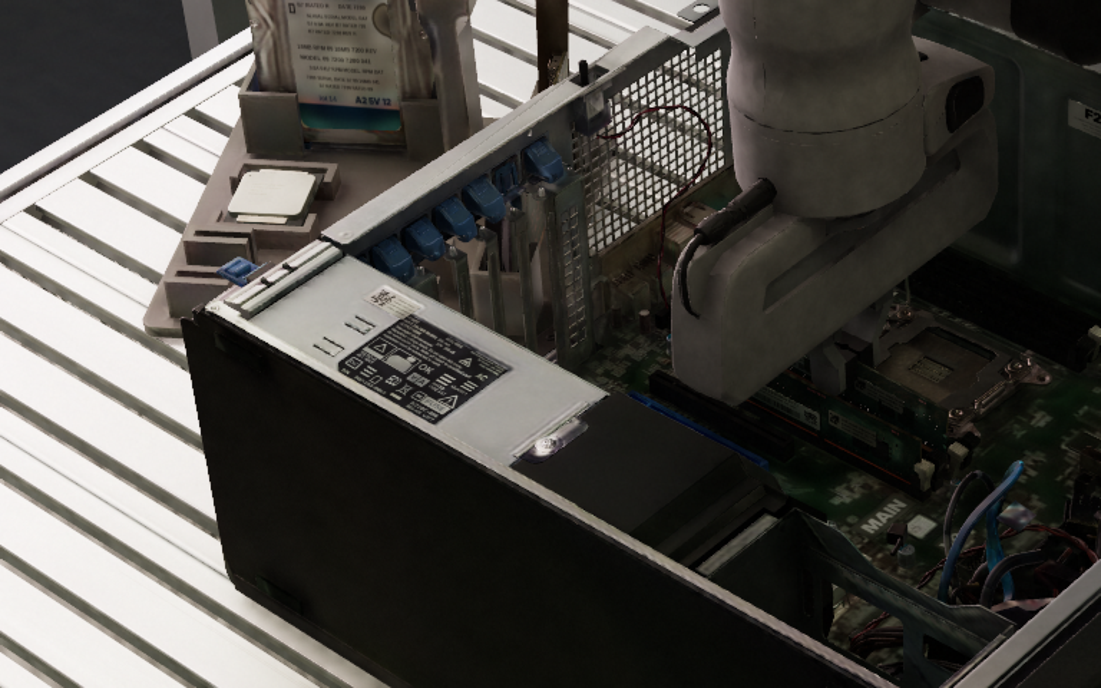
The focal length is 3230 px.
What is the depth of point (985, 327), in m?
1.624
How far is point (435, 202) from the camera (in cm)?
152.5
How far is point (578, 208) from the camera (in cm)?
157.5
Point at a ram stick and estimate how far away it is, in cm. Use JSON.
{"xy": [895, 452], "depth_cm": 152.4}
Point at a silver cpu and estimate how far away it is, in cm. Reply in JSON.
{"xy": [286, 194], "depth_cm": 176.8}
